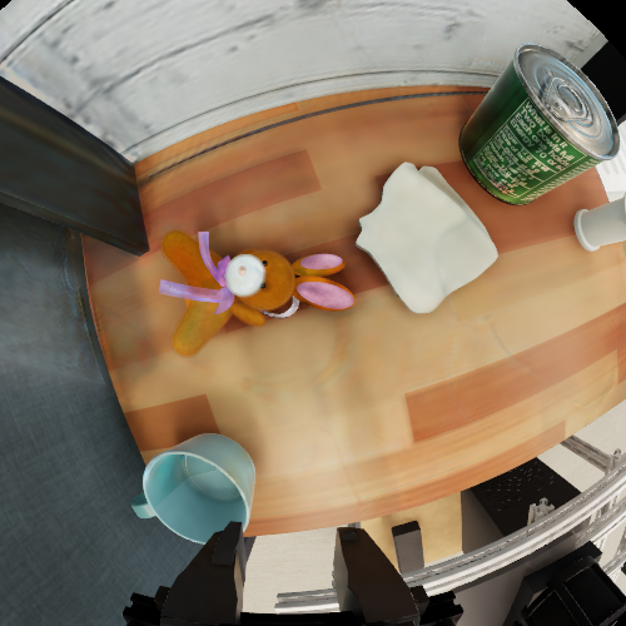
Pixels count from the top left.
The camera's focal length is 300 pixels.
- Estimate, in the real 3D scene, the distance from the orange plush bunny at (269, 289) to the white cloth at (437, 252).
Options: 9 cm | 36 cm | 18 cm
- 9 cm
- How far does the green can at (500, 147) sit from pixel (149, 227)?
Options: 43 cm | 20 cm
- 20 cm
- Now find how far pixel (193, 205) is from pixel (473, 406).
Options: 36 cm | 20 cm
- 20 cm
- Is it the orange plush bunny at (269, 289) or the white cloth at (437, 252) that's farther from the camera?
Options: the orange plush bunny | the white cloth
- the white cloth
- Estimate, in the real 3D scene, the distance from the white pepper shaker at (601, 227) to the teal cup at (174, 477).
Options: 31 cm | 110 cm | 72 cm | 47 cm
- 31 cm
